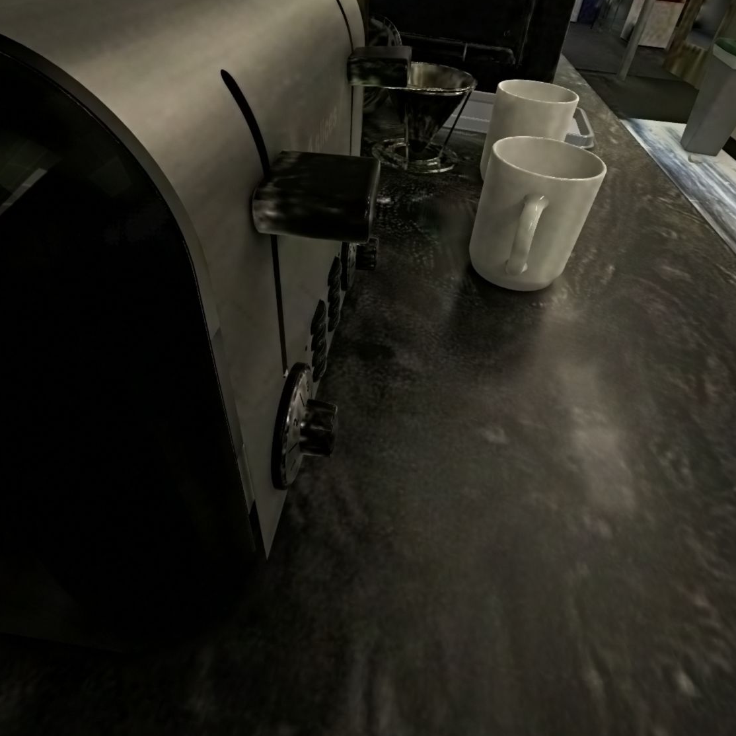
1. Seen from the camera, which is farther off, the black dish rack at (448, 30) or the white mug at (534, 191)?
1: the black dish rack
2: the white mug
1
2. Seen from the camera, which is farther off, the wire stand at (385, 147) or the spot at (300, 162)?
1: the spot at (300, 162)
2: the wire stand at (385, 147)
2
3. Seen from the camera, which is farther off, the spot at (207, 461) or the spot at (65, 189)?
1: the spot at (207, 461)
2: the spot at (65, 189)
1
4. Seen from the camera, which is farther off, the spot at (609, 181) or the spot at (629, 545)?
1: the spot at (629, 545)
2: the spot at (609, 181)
2
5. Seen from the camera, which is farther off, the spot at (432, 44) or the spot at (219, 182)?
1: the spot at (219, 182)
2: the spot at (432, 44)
2
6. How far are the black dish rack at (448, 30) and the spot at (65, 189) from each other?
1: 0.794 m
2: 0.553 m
1
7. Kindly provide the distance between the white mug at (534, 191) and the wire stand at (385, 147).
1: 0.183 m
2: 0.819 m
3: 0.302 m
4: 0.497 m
3
